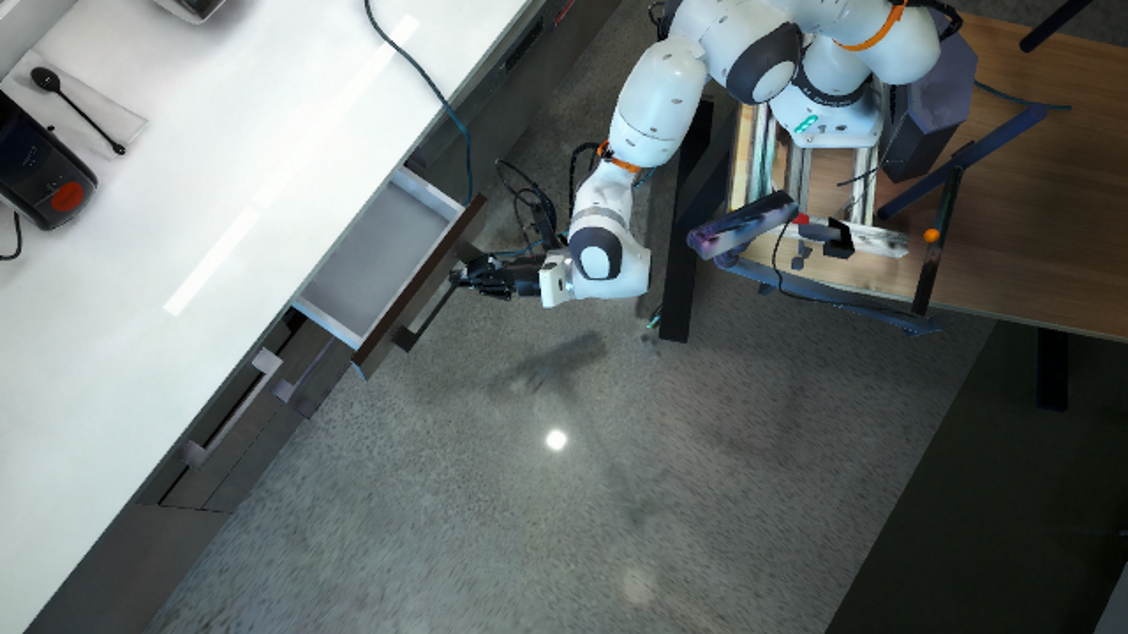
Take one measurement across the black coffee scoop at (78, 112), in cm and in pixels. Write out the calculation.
True span ≈ 19.9 cm
Edges: (33, 67), (121, 154)
Apparent span = sqrt((121 - 33)^2 + (154 - 67)^2) = 124 px
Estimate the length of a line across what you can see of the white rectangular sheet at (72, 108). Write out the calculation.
True span ≈ 22.1 cm
Edges: (10, 71), (128, 142)
Apparent span = sqrt((128 - 10)^2 + (142 - 71)^2) = 138 px
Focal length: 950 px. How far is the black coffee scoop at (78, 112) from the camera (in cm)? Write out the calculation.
Depth = focal length * true span / apparent span = 950 * 19.9 / 124 = 152.5 cm
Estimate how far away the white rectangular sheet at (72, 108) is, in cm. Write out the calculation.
Depth = focal length * true span / apparent span = 950 * 22.1 / 138 = 152.1 cm
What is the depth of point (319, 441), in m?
2.322
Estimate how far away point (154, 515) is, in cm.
164.7
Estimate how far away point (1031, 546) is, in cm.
248.7
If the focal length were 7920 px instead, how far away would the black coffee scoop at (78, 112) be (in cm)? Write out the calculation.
Depth = focal length * true span / apparent span = 7920 * 19.9 / 124 = 1271.0 cm
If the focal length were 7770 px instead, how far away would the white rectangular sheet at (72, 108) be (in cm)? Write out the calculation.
Depth = focal length * true span / apparent span = 7770 * 22.1 / 138 = 1244.3 cm
